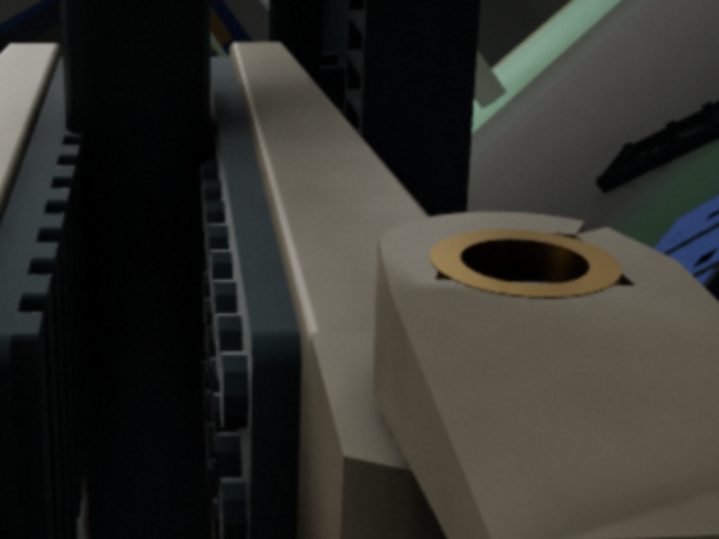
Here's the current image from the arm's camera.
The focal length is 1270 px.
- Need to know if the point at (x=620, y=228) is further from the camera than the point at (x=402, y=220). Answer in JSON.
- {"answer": true}
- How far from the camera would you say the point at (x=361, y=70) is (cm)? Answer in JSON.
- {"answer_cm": 14.8}
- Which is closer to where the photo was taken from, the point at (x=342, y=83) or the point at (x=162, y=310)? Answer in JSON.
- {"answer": "point at (x=162, y=310)"}
